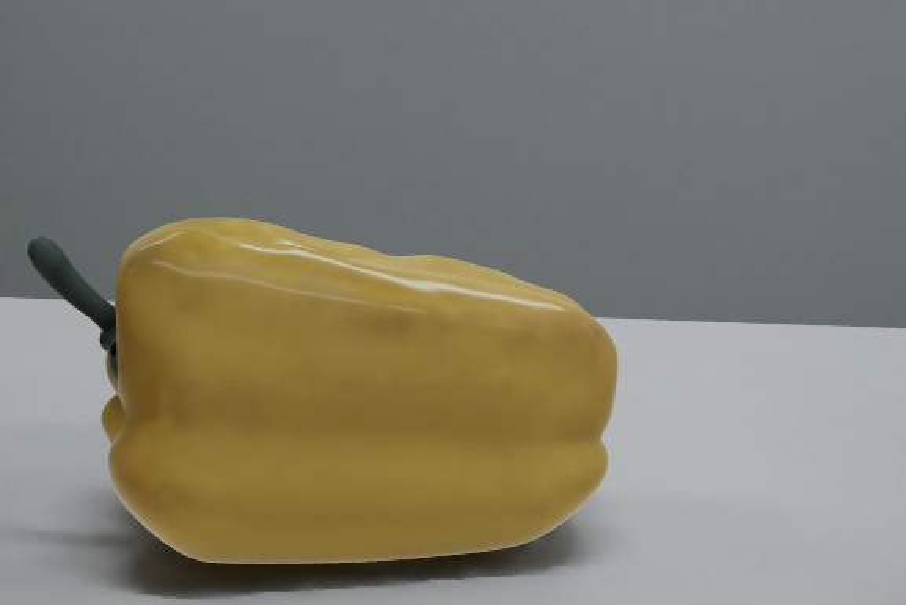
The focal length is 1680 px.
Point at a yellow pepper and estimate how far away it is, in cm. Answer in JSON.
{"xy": [294, 371], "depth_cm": 26.5}
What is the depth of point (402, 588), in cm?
28.1
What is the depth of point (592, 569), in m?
0.292
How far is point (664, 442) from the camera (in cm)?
37.6
